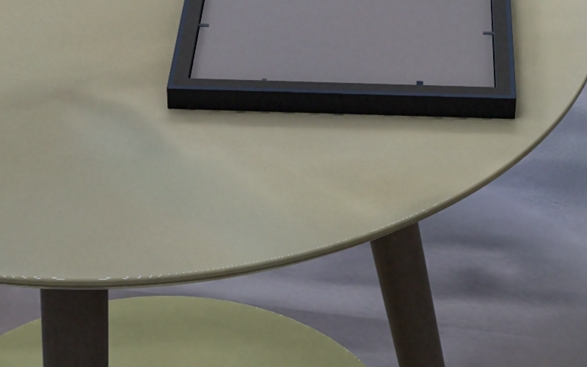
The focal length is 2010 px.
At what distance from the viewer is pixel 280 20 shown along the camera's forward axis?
1.25 meters

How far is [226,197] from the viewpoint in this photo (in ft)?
3.66

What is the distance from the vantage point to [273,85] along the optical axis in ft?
3.87

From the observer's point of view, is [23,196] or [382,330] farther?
[382,330]

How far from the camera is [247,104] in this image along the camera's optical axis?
1180 millimetres

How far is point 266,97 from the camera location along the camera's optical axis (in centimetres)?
117.7

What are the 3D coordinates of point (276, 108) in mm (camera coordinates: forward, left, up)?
(1181, 10, 44)

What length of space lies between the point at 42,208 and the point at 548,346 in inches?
43.12

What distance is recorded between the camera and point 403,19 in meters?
1.25

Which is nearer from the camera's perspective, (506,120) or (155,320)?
(506,120)

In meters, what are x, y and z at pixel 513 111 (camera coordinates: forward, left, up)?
(1.172, -0.129, 0.042)

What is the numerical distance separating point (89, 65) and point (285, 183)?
0.565ft

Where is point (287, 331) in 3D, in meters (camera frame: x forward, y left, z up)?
(1.675, 0.005, -0.123)

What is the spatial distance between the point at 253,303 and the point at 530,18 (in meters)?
0.95

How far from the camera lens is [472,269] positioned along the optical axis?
2.22m

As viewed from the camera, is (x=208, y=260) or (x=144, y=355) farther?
(x=144, y=355)

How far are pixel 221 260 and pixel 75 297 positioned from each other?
0.18 meters

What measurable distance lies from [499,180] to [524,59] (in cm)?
113.1

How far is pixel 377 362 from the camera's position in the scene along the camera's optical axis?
2.09 meters

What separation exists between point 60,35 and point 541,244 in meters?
1.10

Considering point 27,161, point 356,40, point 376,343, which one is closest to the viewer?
point 27,161

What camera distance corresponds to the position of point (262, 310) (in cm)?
169.7

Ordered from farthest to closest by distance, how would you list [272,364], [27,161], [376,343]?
[376,343]
[272,364]
[27,161]
